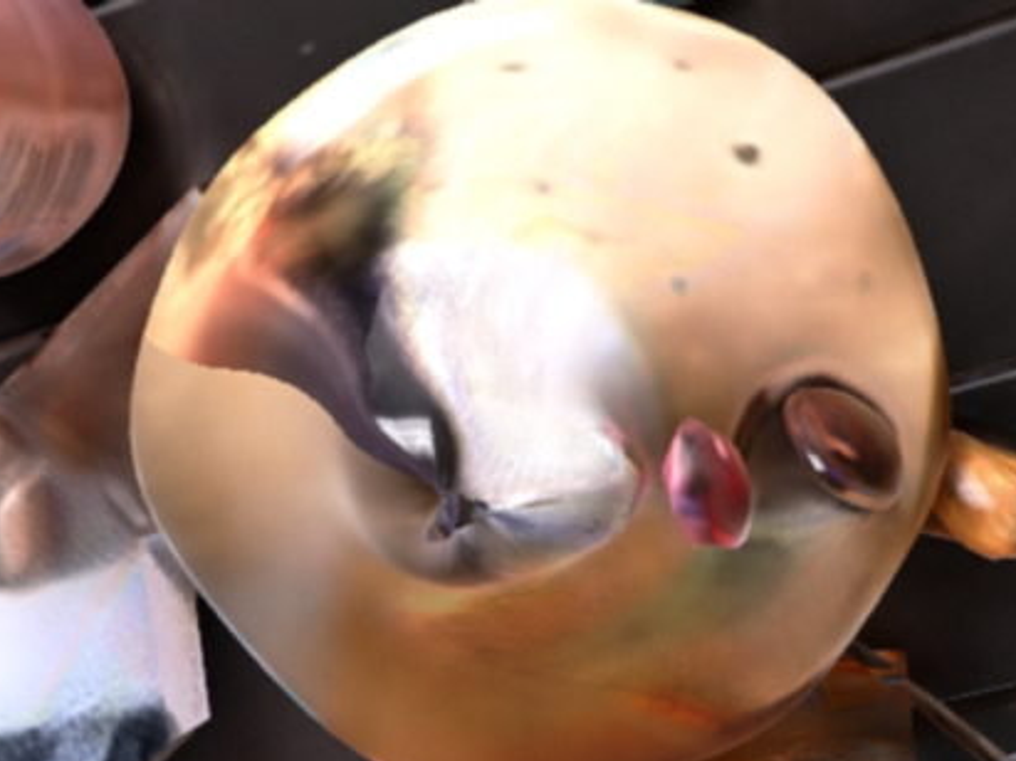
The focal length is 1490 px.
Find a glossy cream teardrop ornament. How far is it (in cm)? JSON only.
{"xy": [564, 327], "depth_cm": 15.7}
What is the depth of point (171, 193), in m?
0.29
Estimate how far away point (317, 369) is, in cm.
15.5
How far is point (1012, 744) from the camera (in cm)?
27.3
